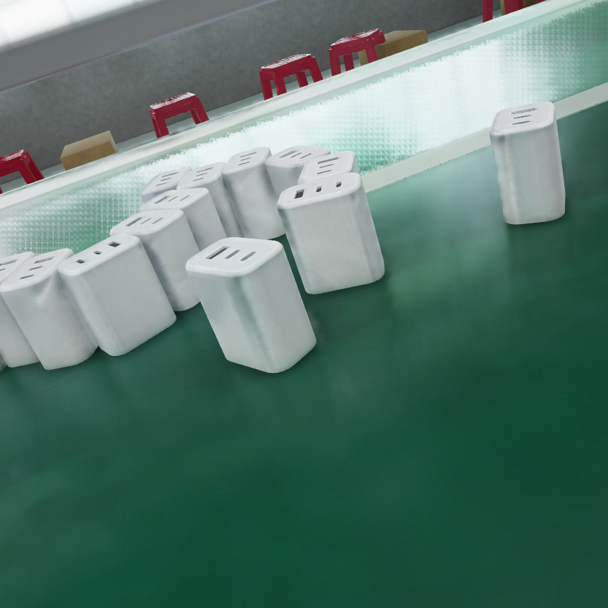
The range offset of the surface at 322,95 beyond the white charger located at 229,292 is 57 centimeters.
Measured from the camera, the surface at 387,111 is 64 centimeters away.
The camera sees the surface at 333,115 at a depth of 70 centimeters.
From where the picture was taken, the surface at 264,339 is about 26 centimeters away.
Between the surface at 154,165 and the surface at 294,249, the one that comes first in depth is the surface at 294,249.
